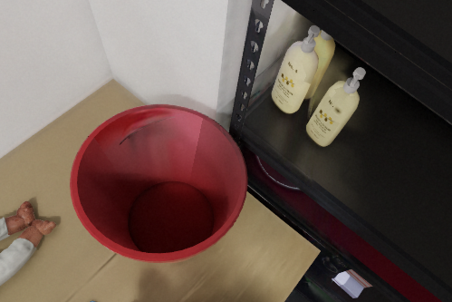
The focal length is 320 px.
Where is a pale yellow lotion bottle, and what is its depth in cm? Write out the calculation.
Pixel: (293, 86)
Endpoints: (279, 71), (310, 84)
Size in the image = √((310 − 279)² + (84 − 71)²) = 34 px
Physical size ≈ 7.2 cm
Distance = focal length × physical size ÷ size in the image = 320 × 7.2 ÷ 34 = 67.8 cm
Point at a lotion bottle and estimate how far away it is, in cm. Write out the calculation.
Pixel: (339, 105)
Endpoints: (324, 96), (352, 114)
Size in the image = √((352 − 324)² + (114 − 96)²) = 33 px
Physical size ≈ 6.5 cm
Distance = focal length × physical size ÷ size in the image = 320 × 6.5 ÷ 33 = 63.0 cm
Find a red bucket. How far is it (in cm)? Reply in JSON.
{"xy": [191, 198], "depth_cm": 89.1}
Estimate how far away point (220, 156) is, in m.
0.709
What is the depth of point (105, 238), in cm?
54.2
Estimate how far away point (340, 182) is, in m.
0.711
